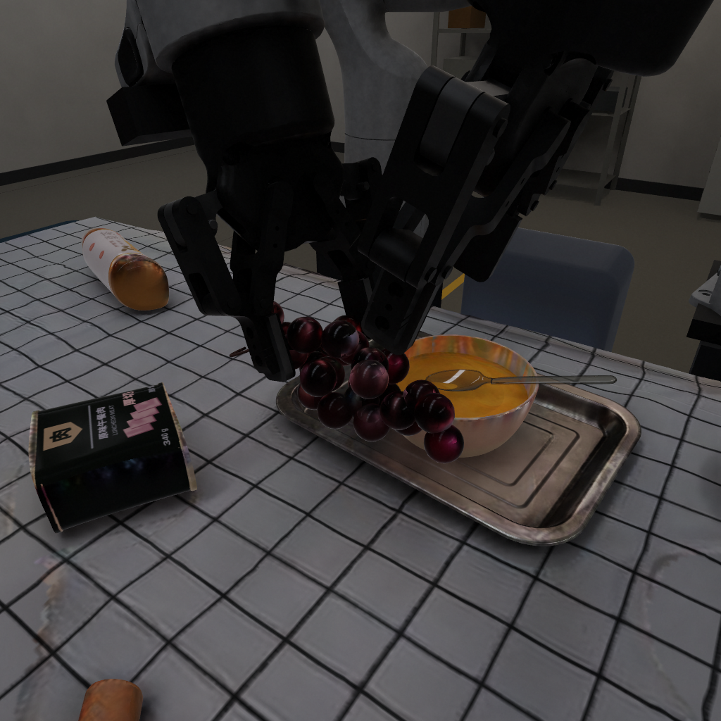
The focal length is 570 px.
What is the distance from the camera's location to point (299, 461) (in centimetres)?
42.5

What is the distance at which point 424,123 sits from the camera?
0.156 meters

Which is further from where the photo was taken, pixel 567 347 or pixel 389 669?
pixel 567 347

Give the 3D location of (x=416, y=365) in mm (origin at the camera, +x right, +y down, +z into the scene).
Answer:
(45, 4, 459)

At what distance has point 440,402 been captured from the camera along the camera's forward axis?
0.902 feet

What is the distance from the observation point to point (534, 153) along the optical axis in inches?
7.32

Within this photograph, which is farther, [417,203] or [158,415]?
[158,415]

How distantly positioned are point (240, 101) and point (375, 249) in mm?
135

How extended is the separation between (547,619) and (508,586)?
0.026 m

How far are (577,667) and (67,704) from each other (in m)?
0.254

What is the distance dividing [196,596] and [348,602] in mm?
87

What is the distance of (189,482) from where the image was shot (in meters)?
0.377

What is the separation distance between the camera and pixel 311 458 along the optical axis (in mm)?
428

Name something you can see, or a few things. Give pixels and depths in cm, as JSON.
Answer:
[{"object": "clear grey spoon", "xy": [462, 379], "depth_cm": 43.7}]

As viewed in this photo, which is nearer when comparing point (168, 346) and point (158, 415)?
point (158, 415)

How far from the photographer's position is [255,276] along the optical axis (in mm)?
290

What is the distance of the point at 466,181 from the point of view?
157mm

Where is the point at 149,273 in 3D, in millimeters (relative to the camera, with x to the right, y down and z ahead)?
(-230, -95, 620)
